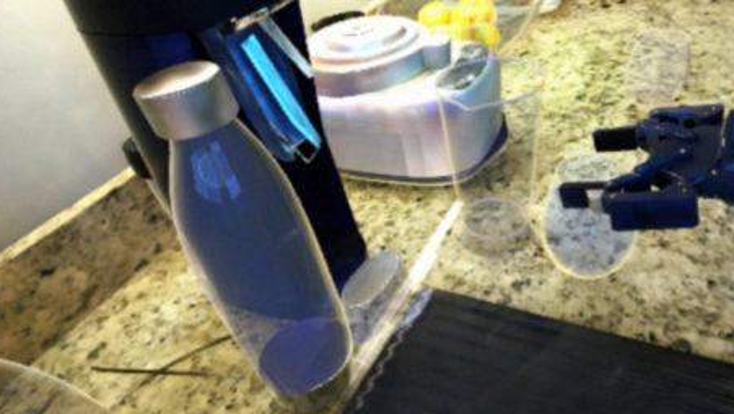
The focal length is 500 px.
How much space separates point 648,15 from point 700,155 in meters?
0.749

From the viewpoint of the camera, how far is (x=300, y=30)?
1.417ft

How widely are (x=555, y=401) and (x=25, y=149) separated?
53.9 centimetres

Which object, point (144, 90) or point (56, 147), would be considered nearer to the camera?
point (144, 90)

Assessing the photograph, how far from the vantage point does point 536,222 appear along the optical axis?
54.0 centimetres

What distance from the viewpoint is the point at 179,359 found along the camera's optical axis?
19.32 inches

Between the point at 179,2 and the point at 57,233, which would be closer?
the point at 179,2

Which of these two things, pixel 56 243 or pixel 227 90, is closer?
pixel 227 90

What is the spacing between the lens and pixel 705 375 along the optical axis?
341mm

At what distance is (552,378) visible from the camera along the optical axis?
1.207ft

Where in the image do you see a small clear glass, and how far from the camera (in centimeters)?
(664, 75), 63.2 centimeters

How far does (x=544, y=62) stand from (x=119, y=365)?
77.6 cm

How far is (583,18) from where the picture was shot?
0.991 meters

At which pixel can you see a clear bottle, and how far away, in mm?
[254,242], 305 mm

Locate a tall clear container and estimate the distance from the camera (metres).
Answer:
[485, 134], 0.424 metres

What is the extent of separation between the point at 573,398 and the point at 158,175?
1.269 feet

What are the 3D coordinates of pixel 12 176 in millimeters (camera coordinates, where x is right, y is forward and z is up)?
(-335, 519, 27)

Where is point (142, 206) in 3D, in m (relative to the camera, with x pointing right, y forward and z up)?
(-0.256, 0.611, -0.001)

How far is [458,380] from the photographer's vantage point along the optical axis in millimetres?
384

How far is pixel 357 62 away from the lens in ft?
1.929
